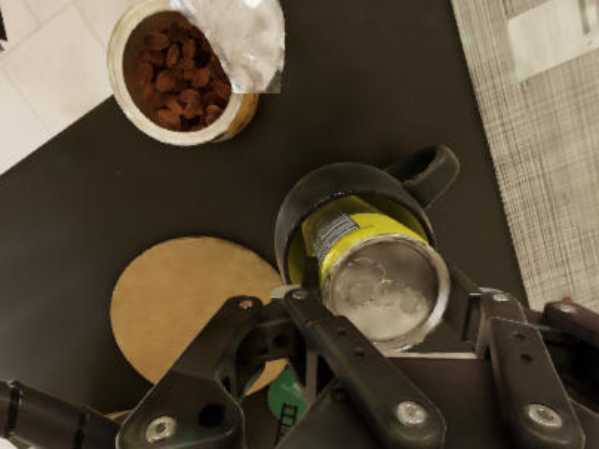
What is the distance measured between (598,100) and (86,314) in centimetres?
49.5

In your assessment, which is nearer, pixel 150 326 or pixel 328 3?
pixel 328 3

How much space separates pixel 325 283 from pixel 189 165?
0.19 meters

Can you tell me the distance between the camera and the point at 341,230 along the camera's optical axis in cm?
14.5

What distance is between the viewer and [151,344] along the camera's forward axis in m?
0.32

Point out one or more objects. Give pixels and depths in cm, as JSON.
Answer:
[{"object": "opened can", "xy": [252, 52], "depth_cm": 18.4}]

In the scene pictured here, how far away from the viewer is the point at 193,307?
0.30 metres

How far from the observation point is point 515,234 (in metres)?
0.28

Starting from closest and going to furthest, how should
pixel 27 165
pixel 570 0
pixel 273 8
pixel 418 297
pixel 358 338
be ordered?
1. pixel 358 338
2. pixel 418 297
3. pixel 273 8
4. pixel 570 0
5. pixel 27 165

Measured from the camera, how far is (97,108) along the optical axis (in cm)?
25.9

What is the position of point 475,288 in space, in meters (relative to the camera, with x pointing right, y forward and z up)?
(0.069, 0.122, -0.025)

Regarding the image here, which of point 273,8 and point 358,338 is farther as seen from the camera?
point 273,8

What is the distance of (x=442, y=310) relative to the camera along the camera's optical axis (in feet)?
0.44

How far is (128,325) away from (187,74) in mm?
240

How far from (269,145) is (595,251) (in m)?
0.31

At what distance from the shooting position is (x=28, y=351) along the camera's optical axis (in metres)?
0.33

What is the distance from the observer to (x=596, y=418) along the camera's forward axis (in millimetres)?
66

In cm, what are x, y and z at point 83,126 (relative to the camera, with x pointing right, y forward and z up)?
(-18.1, 26.4, 8.2)
